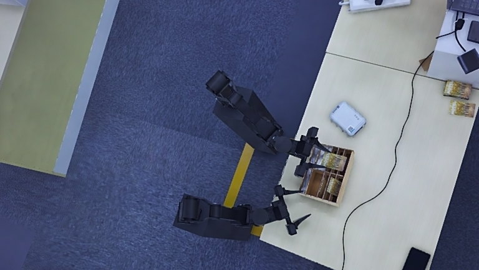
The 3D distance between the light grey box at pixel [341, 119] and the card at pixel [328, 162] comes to 0.2m.
